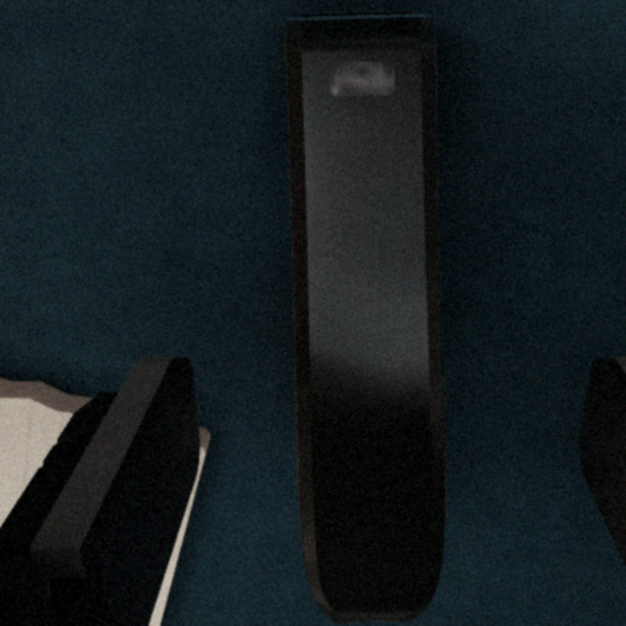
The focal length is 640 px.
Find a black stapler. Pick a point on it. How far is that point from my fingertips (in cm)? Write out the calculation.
Where the fingertips would meet: at (390, 411), depth ≈ 10.0 cm
Black stapler: at (359, 369), depth ≈ 11.5 cm
Forward = object depth − fingertip depth = 11.5 − 10.0 = 1.5 cm
Right of the fingertips ≈ -0.5 cm
Down from the fingertips ≈ -0.3 cm
Straight-line distance = √(forward² + right² + down²) = √(1.5² + (-0.5)² + (-0.3)²) = 1.6 cm
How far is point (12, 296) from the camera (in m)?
0.17
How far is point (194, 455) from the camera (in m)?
0.10
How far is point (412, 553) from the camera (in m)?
0.12
